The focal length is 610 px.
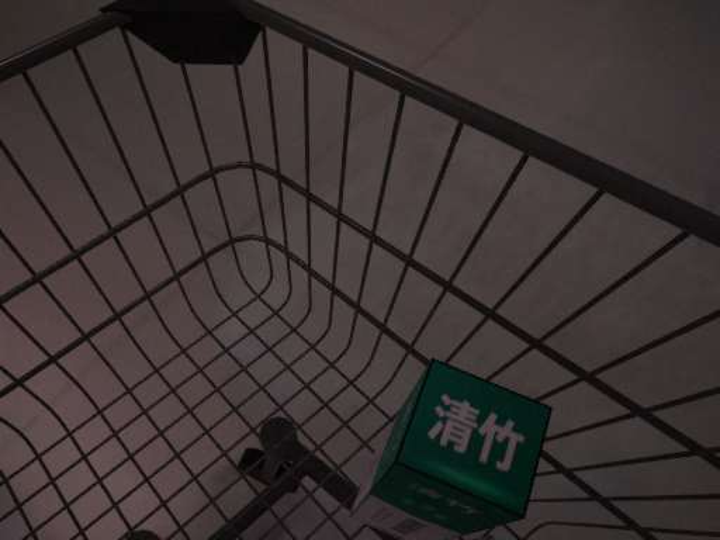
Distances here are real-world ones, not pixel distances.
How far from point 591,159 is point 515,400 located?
10.3 centimetres

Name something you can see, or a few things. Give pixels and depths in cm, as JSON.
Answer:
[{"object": "grey metal shopping cart", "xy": [155, 18], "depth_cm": 29.9}]

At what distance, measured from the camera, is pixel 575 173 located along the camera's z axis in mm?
205

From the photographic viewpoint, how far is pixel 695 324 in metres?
0.213

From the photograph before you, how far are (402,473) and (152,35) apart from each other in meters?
0.246

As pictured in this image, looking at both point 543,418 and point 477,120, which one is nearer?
point 477,120

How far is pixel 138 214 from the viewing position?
37.8cm

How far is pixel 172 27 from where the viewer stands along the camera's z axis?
0.306m

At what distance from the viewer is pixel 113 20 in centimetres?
29.4

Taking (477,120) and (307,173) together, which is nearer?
(477,120)

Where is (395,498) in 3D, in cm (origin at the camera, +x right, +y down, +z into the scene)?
(1.8, 11.2, 30.0)

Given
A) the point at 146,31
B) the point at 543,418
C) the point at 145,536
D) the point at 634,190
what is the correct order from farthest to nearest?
the point at 145,536
the point at 146,31
the point at 543,418
the point at 634,190

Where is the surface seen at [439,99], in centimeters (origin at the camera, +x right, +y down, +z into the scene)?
(3.0, -6.5, 23.2)

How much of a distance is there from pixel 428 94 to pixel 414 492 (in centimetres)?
16.9

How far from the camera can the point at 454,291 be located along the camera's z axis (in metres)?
0.321

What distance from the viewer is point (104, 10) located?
0.294 metres

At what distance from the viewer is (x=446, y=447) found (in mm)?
241

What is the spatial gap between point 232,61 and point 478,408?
0.221 m
